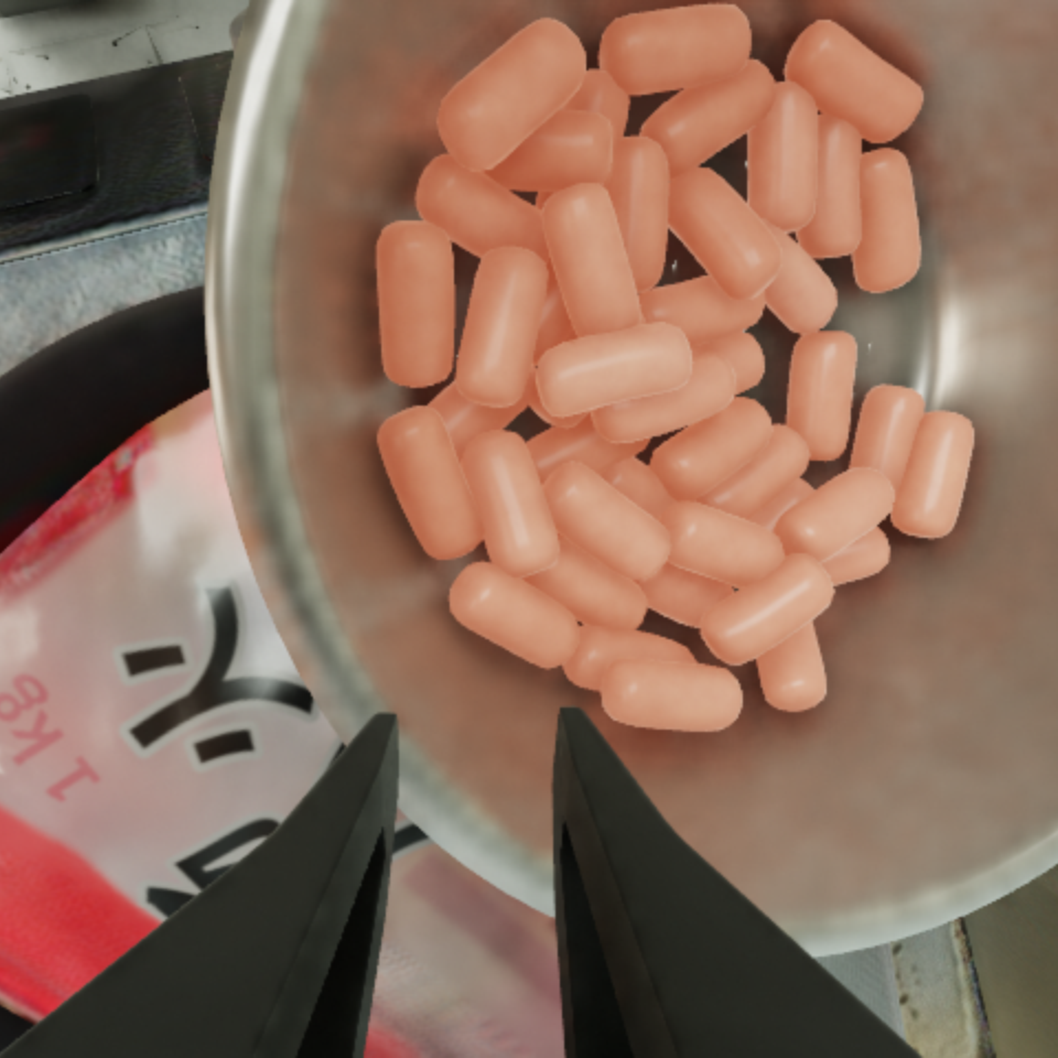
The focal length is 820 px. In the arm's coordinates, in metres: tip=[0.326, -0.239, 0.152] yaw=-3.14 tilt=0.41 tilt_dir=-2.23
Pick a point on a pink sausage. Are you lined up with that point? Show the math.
Pink sausage: at (884, 258)
Where the gripper would land: (398, 595)
Gap right in the picture ≈ 0.148 m
Gap up in the picture ≈ 0.089 m
Picture right, in the arm's axes = (cos(yaw), sin(yaw)) = (cos(-3.14), sin(-3.14)) = (-1.000, -0.002)
Picture up, in the arm's axes = (-sin(yaw), cos(yaw)) = (0.002, -1.000)
Move = gap right × picture right + gap up × picture up = 0.148 × (-1.000, -0.002) + 0.089 × (0.002, -1.000) = (-0.148, -0.089) m
Goal = tip + move = (0.326, -0.239) + (-0.148, -0.089) = (0.178, -0.328) m
Distance to move = √((-0.148)² + (-0.089)²) = 0.173 m
Lined up (within 0.02 m)? 0.173 ≥ 0.02, so no
